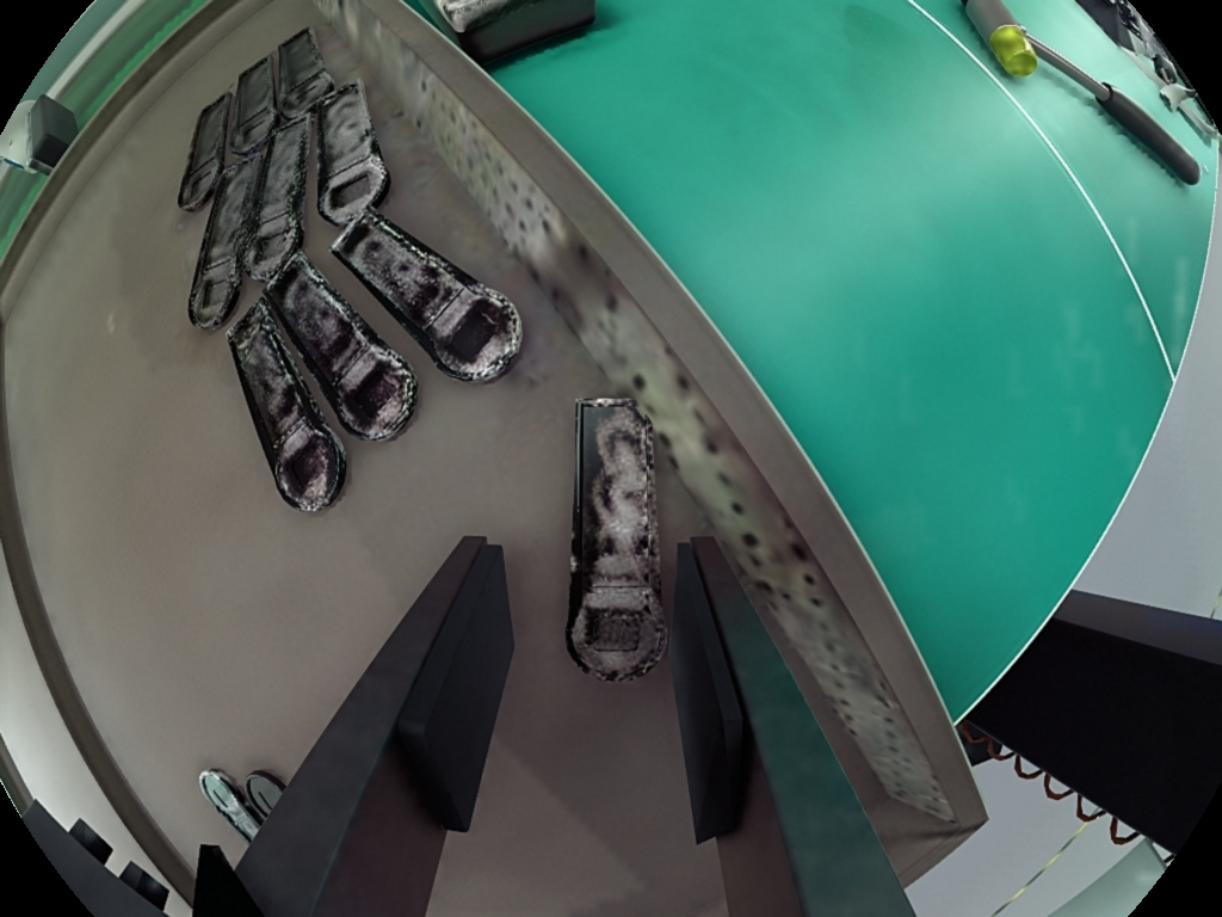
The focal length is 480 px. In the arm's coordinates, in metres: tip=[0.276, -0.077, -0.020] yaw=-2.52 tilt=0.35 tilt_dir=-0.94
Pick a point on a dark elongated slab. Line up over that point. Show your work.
Dark elongated slab: pixel (628, 583)
Going straight down, the gripper lands at: (590, 590)
Offset right in the image ≈ 0.007 m
Offset up in the image ≈ 0.001 m
Image right, in the arm's axes = (cos(yaw), sin(yaw)) = (cos(-2.52), sin(-2.52)) = (-0.813, -0.582)
Image up, in the arm's axes = (-sin(yaw), cos(yaw)) = (0.582, -0.813)
Move = offset right × image right + offset up × image up = 0.007 × (-0.813, -0.582) + 0.001 × (0.582, -0.813) = (-0.005, -0.005) m
Target = tip + move = (0.276, -0.077) + (-0.005, -0.005) = (0.271, -0.082) m
Length of the move = √((-0.005)² + (-0.005)²) = 0.007 m
Lined up before the move (within 0.02 m)? 0.007 < 0.02, so yes
